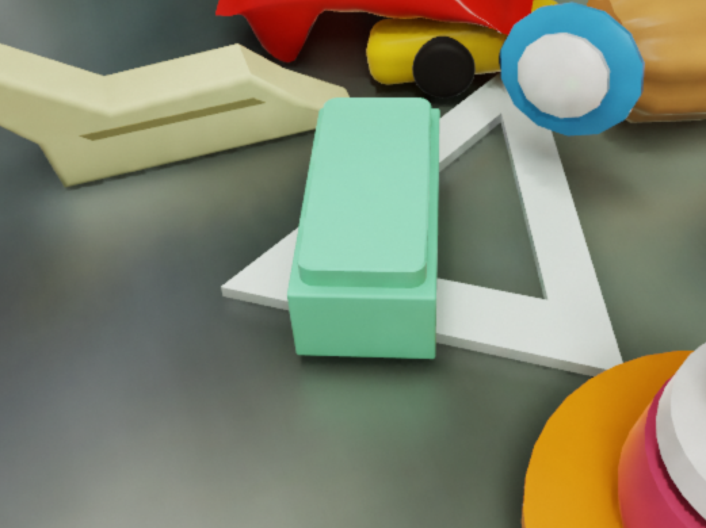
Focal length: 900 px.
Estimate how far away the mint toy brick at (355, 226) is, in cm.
17.6
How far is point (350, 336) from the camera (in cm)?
17.0
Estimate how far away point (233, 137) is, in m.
0.224
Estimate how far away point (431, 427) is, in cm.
16.7
